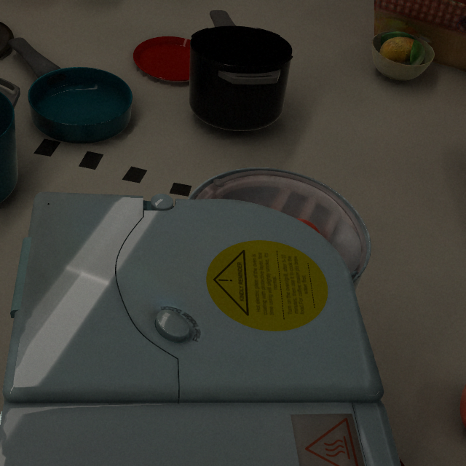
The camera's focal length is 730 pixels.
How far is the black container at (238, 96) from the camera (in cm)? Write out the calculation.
Physical span ~ 10.8 cm
Edge pixels: (189, 63), (287, 81)
Apparent span = sqrt((287 - 189)**2 + (81 - 63)**2) = 100 px
Depth = focal length * physical span / apparent span = 730 * 10.8 / 100 = 78.8 cm
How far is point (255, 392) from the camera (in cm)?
33.9
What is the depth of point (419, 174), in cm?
81.5
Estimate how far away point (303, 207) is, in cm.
48.1
